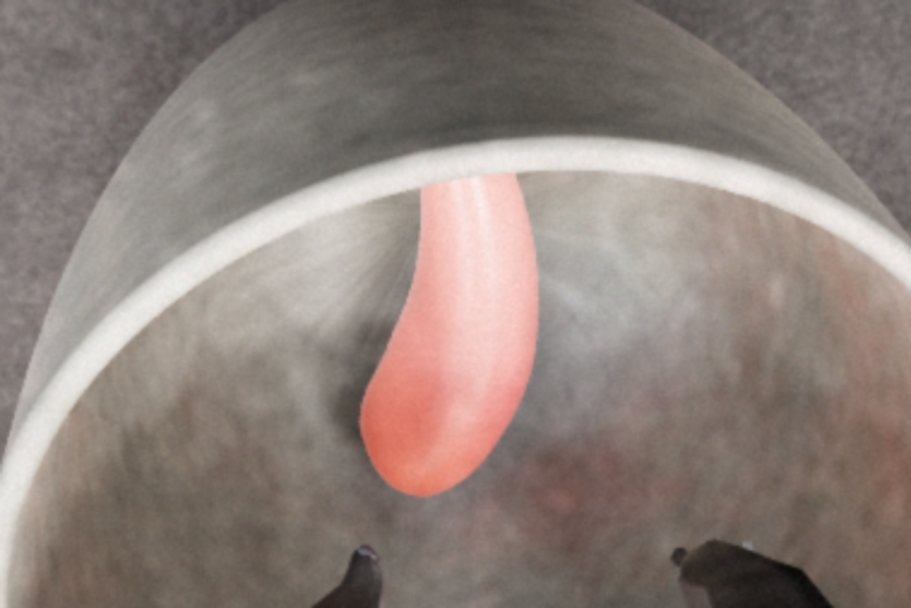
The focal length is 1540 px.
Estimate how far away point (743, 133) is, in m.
0.135
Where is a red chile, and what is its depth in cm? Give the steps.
Pixel: (438, 416)
Opposite edges: (400, 317), (533, 353)
Span in pixels = √((533 − 400)² + (353 − 317)²) = 138 px
Actual span ≈ 1.9 cm
Depth = focal length × actual span ÷ span in pixels = 1540 × 1.9 ÷ 138 = 21.2 cm
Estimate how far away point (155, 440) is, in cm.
20.6
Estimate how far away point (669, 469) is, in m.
0.226
